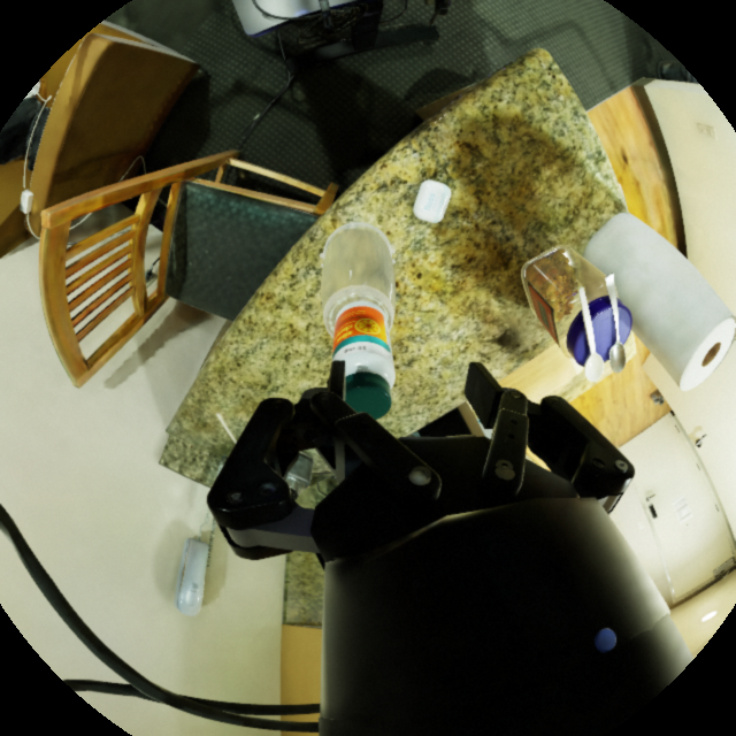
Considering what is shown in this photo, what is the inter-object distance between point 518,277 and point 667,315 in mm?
263

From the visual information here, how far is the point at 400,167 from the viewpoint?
1.125 ft

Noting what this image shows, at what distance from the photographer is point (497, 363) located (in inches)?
23.45

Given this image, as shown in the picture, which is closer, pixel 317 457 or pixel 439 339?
pixel 439 339

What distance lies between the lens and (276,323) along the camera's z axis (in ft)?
1.68

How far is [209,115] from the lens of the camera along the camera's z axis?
85.8cm

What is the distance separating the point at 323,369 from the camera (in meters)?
0.59

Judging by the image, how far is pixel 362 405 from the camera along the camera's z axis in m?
0.21

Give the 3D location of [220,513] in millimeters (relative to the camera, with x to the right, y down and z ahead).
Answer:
(-39, 38, 66)

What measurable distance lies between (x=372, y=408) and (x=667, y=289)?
0.43 m

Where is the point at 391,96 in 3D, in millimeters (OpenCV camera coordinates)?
(97, -1120, 881)

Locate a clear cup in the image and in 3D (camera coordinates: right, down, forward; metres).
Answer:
(362, 276), at (-0.005, -0.088, 0.282)

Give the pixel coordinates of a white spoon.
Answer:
[592,360]

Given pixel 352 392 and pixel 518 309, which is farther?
pixel 518 309

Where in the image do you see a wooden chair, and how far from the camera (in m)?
[223, 269], 0.751 m

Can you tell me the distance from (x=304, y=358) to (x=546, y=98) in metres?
0.61

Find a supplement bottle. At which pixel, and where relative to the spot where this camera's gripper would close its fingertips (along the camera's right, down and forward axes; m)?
(361, 345), offset (-0.027, -0.018, 0.048)

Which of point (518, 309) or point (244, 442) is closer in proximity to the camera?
point (244, 442)

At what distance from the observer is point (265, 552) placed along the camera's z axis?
3.00 inches

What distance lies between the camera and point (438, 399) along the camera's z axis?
664 mm
